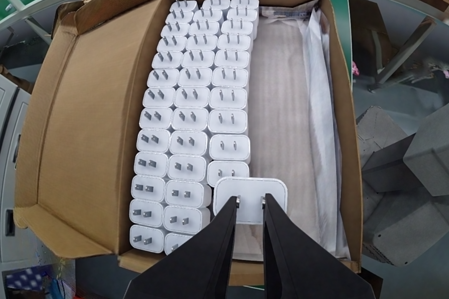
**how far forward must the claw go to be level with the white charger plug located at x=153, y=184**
Roughly 7.8 centimeters.

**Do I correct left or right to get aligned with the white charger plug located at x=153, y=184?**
Left.

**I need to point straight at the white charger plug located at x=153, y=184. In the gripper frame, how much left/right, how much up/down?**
Left: 10.4 centimeters; down: 5.8 centimeters.

